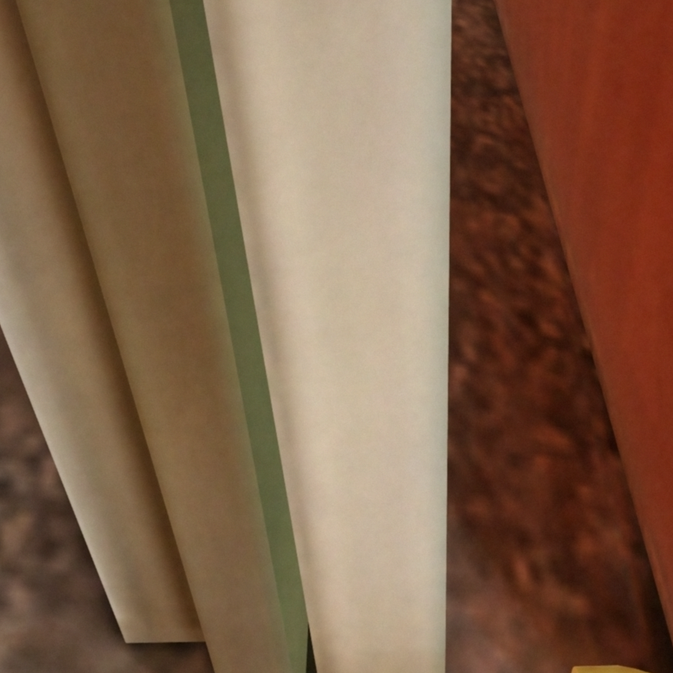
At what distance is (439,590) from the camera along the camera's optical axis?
0.085 metres

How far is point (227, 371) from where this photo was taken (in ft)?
0.273

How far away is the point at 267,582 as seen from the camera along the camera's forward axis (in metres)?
0.105

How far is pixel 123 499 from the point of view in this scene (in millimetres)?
114

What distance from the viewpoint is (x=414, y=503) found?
0.077 metres

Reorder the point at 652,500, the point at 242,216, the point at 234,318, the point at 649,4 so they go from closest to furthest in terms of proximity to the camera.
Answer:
the point at 242,216 < the point at 234,318 < the point at 649,4 < the point at 652,500

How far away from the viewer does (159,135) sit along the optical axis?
0.222 feet

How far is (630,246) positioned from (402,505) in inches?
3.65

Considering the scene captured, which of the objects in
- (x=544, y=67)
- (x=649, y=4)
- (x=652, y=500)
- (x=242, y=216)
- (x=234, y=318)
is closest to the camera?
(x=242, y=216)

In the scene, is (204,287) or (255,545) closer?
(204,287)

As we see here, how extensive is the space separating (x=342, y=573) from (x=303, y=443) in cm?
1.7

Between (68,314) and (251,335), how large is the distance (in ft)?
0.056

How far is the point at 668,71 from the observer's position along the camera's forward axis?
12.4 cm

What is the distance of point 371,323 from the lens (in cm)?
6.4

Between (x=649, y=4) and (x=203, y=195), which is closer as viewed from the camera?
(x=203, y=195)

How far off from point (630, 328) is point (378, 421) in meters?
0.102

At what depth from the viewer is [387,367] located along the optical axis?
0.067 meters

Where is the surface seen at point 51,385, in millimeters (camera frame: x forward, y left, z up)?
(101, 28, -5)

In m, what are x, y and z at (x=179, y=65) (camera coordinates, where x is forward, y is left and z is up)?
(0.064, 0.010, 0.017)

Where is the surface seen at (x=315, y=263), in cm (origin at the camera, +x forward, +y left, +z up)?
(6.1, 0.1, 0.4)

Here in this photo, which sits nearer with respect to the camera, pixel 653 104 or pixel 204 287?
pixel 204 287

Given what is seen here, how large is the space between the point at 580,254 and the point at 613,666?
12.8cm
